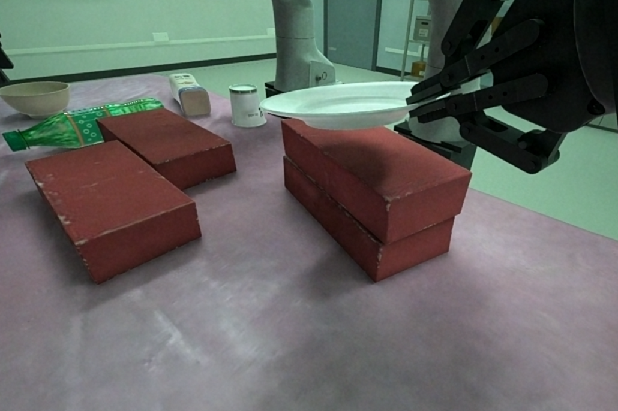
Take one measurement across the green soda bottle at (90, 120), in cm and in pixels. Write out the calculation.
Actual size ≈ 6.2 cm
Opposite edges: (88, 107), (94, 143)
Size in the image = √((94 − 88)² + (143 − 107)²) = 36 px
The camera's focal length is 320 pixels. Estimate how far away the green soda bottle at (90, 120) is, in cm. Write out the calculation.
Depth = focal length × actual size / size in the image = 320 × 6.2 / 36 = 55.1 cm
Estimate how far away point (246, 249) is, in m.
0.379
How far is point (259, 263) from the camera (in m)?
0.360
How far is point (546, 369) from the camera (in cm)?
27.4
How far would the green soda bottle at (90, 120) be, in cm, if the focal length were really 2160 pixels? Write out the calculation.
Depth = focal length × actual size / size in the image = 2160 × 6.2 / 36 = 372.0 cm
